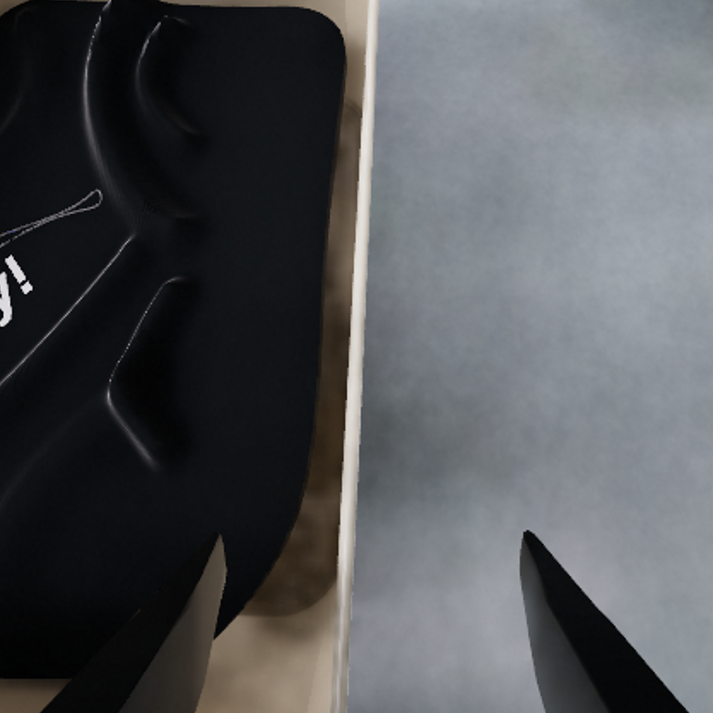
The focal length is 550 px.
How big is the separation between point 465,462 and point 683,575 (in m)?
0.131

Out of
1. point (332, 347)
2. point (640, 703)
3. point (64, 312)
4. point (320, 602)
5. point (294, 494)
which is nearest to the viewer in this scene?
point (640, 703)

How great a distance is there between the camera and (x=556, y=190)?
368 mm

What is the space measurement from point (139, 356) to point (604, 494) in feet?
0.869

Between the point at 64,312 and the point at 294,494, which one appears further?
the point at 64,312

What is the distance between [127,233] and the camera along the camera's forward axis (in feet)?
0.907

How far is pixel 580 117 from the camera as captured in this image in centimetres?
37.6

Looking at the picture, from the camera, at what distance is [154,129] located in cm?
28.0

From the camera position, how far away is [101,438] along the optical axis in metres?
0.257

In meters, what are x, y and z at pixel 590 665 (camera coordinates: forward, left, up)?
(0.079, -0.030, -0.037)

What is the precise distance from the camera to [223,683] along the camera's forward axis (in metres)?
0.252

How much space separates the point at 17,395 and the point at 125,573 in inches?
3.49

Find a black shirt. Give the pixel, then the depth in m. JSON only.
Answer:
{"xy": [175, 247], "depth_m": 0.265}

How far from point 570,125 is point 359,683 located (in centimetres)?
37.2

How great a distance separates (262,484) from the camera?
23.8 cm

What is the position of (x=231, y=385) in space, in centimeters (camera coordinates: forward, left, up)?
(25.1, 5.2, -0.8)

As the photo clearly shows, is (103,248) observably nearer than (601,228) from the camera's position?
Yes

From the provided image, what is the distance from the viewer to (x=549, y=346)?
352 millimetres
